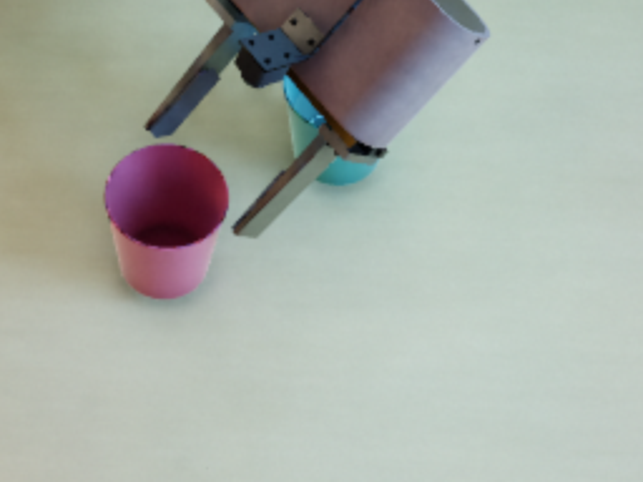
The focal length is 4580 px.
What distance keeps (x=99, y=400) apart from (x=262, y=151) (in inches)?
8.16

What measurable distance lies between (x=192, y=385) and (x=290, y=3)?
245mm

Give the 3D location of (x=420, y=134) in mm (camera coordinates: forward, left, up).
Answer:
(2903, -63, 68)

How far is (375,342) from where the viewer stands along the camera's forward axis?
9.262 ft

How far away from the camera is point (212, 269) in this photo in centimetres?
284.4

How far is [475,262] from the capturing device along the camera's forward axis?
2.86 metres

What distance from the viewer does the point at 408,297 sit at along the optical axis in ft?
9.32

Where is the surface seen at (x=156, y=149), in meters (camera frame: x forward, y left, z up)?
(2.796, 0.100, 0.056)

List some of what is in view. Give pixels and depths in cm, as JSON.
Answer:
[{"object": "pink plastic cup", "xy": [167, 204], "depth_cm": 283.8}]

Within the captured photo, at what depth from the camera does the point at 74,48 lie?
2.92m

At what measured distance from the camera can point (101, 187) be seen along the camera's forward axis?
2.87 m

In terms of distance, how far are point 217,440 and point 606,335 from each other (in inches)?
9.95

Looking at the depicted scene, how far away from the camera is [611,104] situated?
9.588 ft

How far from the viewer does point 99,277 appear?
283.7cm

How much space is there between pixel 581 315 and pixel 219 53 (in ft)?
0.92
